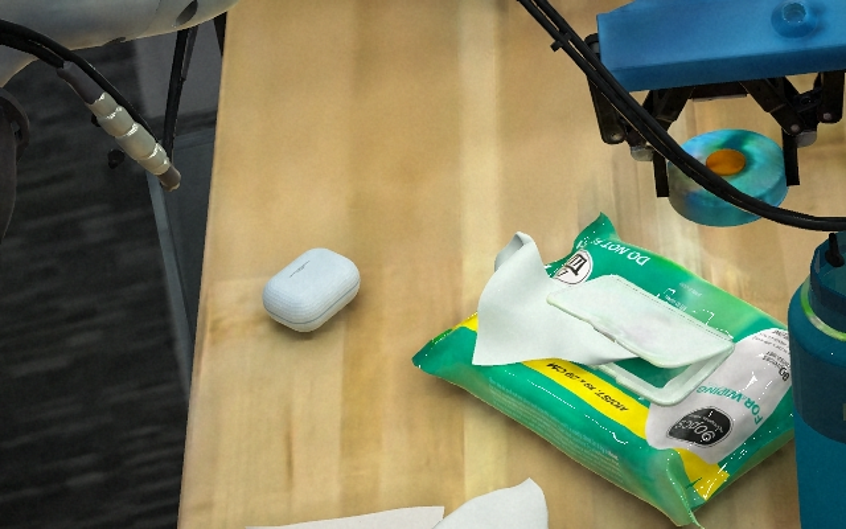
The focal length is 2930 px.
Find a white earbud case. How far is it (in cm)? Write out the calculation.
Pixel: (309, 304)
Edge pixels: (275, 319), (348, 259)
Span in pixels = √((348 − 275)² + (319 − 259)²) = 94 px
True span ≈ 6.3 cm
Distance = focal length × true span / span in pixels = 2930 × 6.3 / 94 = 196.4 cm
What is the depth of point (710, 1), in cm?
148.5
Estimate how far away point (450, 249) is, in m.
1.980
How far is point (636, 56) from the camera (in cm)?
147.5
